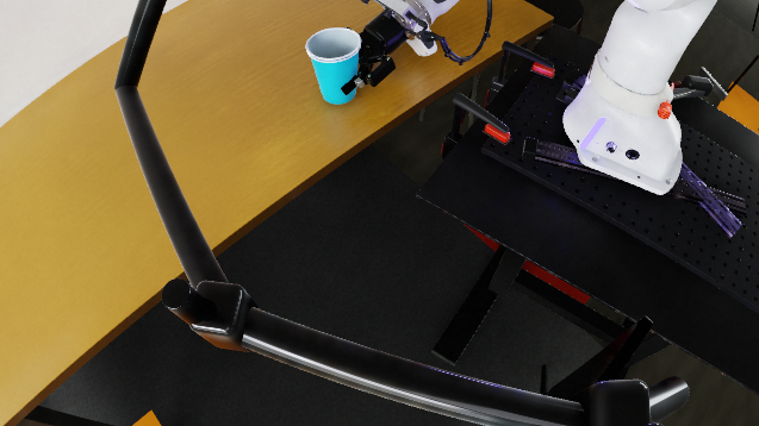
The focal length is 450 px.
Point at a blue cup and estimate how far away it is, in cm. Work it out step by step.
Pixel: (342, 50)
Edge pixels: (313, 66), (357, 66)
Span in pixels = 357 - 313 = 44 px
True span ~ 7.7 cm
Distance = focal length * true span / span in pixels = 450 * 7.7 / 44 = 78.8 cm
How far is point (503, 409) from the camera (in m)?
0.214
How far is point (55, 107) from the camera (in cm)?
83.7
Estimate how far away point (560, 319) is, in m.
1.363
